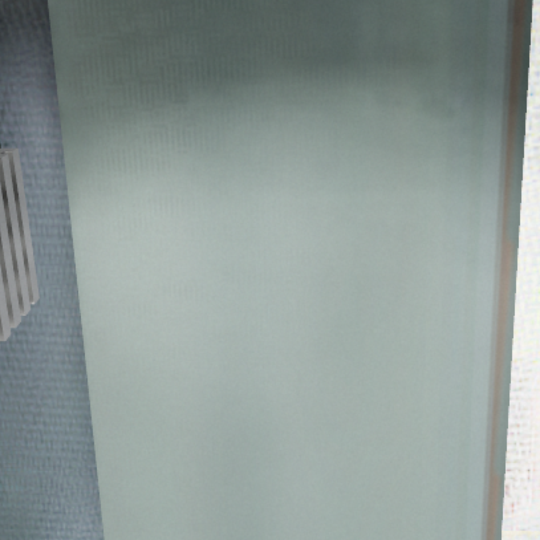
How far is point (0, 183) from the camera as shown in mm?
103

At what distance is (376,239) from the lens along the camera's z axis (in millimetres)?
115

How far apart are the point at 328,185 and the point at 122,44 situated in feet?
0.112

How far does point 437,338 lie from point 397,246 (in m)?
0.015

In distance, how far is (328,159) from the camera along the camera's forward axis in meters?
0.113

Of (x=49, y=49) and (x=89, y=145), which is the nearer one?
(x=89, y=145)

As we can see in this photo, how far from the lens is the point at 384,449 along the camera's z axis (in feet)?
0.405

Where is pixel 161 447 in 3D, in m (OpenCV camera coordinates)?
(-0.017, 0.028, 0.127)

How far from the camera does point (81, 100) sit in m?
0.114

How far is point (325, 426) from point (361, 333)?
16 millimetres

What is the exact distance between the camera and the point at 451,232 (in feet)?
0.374

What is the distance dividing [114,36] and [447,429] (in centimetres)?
7.5

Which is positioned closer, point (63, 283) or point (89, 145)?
point (89, 145)

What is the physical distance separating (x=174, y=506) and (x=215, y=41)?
72 mm

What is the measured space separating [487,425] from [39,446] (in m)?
0.096

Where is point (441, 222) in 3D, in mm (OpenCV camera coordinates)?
(24, -7, 114)

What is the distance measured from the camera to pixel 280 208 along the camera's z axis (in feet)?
0.378

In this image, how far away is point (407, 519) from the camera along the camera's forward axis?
4.97 inches

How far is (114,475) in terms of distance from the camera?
129 millimetres

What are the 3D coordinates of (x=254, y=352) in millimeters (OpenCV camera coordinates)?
(-2, 12, 121)

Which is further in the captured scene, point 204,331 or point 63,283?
point 63,283
